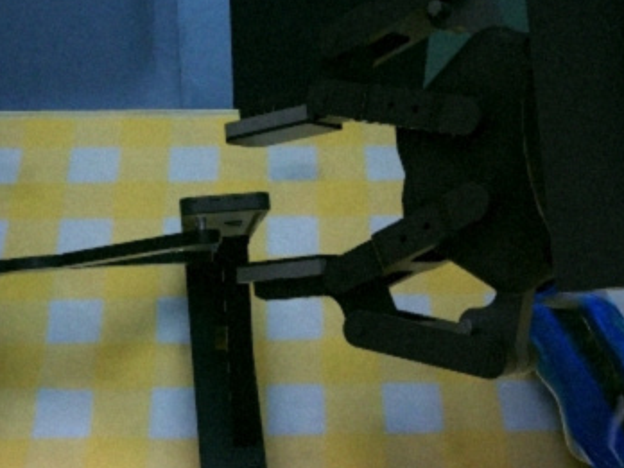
> Check which of the point at (x=379, y=169) and the point at (x=112, y=359) is farther from the camera. Tell me briefly.
The point at (x=379, y=169), I'd say.
> How far is the black laptop stand at (x=226, y=467) from me, looking through this camera? Tell me briefly.
Approximately 54.5 cm.
> How far from the black laptop stand at (x=226, y=467) is the point at (x=488, y=282)? Tell me briefly.
Approximately 20.4 cm.
> I want the one farther from the camera, the point at (x=488, y=282) or the point at (x=92, y=217). Tell me briefly.
The point at (x=92, y=217) is further away.
